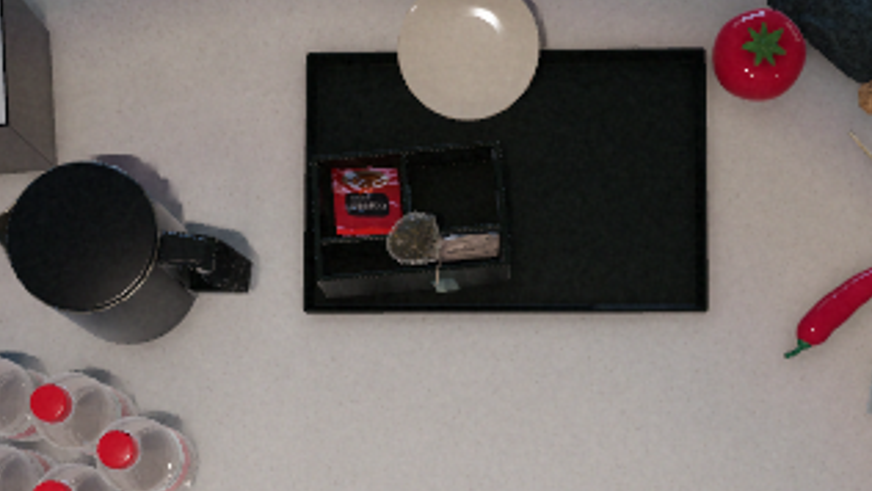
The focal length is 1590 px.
- gripper opening for the black kettle seen at (100,263) (metres): 0.12
